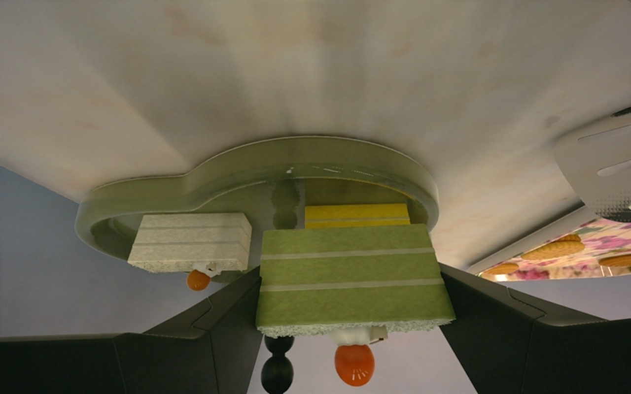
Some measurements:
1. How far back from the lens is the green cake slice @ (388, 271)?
8.7 centimetres
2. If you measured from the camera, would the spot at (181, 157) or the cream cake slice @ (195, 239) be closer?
The spot at (181, 157)
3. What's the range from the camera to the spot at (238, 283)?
8.1 centimetres
